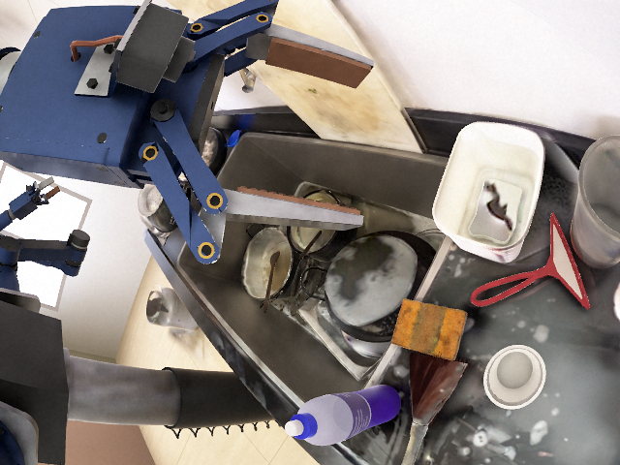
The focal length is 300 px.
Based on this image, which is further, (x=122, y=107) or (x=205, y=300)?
(x=205, y=300)

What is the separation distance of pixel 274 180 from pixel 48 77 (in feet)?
3.477

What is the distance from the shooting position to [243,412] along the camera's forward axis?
676mm

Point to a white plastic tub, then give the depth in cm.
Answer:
(524, 170), 37.4 cm

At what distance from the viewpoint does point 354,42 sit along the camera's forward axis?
327 millimetres

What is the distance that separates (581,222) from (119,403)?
0.799 meters

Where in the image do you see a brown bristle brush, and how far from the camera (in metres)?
(425, 387), 0.356 metres

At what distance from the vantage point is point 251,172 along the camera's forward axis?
1057 mm

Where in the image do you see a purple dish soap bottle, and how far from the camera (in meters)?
(327, 410), 0.273 meters

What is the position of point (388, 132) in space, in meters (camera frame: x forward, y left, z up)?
(0.513, -0.143, 0.182)

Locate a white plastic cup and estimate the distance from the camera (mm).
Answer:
(524, 377), 294 mm

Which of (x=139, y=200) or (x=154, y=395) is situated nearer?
(x=154, y=395)

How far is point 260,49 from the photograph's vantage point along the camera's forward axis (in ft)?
0.443

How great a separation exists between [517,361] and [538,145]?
0.286 m

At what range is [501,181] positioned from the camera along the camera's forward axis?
39.6cm

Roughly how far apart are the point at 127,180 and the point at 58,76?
0.061 metres

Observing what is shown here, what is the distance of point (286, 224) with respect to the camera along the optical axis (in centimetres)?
13.4

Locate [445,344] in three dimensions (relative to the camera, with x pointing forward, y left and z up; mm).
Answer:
(369, -188, -156)

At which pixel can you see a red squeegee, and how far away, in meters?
(563, 268), 0.298 meters

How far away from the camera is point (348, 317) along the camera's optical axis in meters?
0.778

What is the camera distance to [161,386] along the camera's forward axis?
546 millimetres

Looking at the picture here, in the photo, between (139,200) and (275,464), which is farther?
(275,464)
